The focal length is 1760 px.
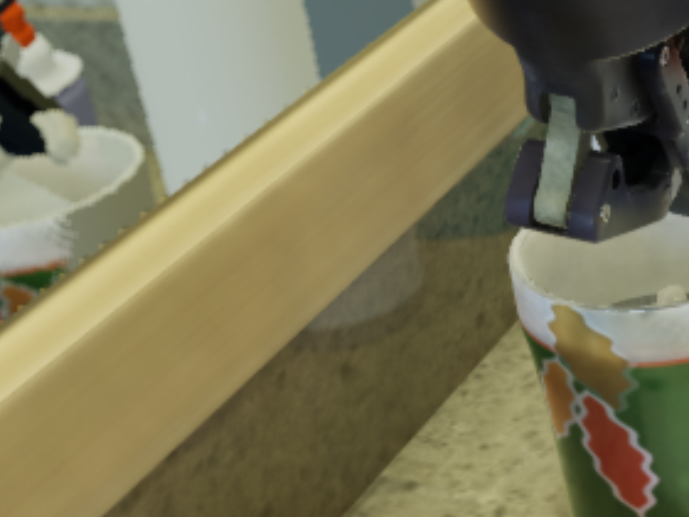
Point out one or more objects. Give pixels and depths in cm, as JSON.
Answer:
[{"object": "mug", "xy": [668, 491], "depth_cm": 54.9}]

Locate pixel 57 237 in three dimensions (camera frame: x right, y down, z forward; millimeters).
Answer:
(-84, -6, 519)

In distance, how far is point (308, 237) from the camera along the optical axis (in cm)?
60.0

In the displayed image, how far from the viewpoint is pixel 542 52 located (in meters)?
0.437

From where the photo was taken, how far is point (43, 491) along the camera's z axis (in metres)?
0.501

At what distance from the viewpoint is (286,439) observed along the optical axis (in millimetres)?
600

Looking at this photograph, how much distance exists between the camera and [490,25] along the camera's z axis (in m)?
0.444

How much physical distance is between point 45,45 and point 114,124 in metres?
0.038

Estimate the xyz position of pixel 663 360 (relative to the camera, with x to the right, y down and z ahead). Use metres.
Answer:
(0.095, 0.030, 0.522)

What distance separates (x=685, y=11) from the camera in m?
0.425

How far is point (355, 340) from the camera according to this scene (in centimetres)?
63.0

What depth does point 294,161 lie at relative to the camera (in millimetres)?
591
